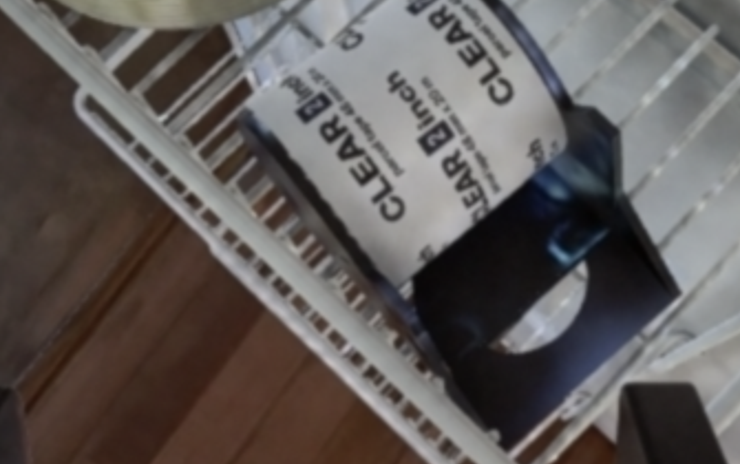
**Question:** So how far is the surface at (149, 412) from the surface at (484, 193), in metres?
**Answer:** 0.846

**Question:** What's the camera depth reading for the surface at (153, 396), in metres?
**Answer:** 1.043

**Question:** How far is the surface at (149, 412) from me, looking through this camera, in metres?
**Answer:** 1.040

**Question:** Tell me the distance between the camera and the surface at (420, 164). Answer in metres.
**Answer:** 0.230

